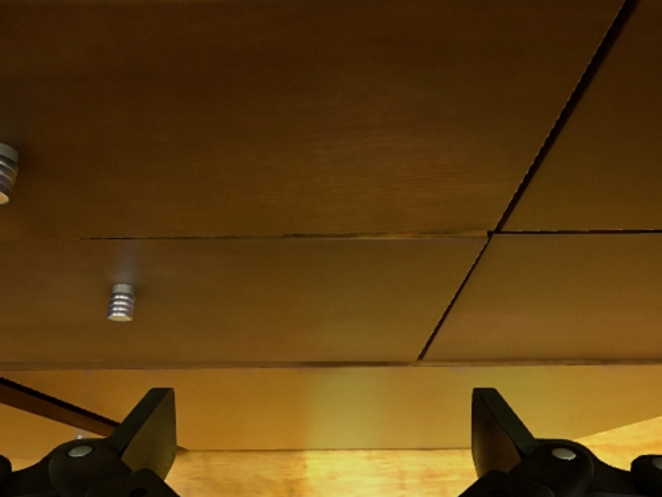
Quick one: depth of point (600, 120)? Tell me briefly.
Along the camera's viewing axis, point (600, 120) is 16.7 cm out.
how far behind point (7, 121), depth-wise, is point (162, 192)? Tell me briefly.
Behind point (7, 121), at a greater camera distance, sits point (162, 192), by 3.8 cm.
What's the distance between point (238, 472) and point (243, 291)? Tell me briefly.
The direct distance between point (238, 472) and point (243, 291) works out to 90.3 cm.
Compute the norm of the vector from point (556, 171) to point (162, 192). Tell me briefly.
The vector from point (556, 171) to point (162, 192) has a length of 14.0 cm.
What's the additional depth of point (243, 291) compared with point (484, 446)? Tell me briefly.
With point (484, 446) set to zero depth, point (243, 291) sits at 14.9 cm.
